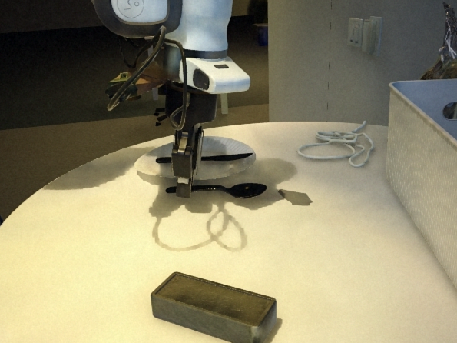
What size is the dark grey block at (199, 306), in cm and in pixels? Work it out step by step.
Actual size: about 13.1 cm
Opposite edges: (151, 293), (273, 326)
Apparent size = sqrt((273 - 151)^2 + (326 - 293)^2) = 126 px
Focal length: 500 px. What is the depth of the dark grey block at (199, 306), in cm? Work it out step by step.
Distance = focal length * actual size / apparent size = 500 * 13.1 / 126 = 52.0 cm
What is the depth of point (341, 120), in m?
2.29
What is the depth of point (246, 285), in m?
0.58
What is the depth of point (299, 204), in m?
0.77
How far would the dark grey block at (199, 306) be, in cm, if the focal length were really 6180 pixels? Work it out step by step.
Distance = focal length * actual size / apparent size = 6180 * 13.1 / 126 = 642.5 cm
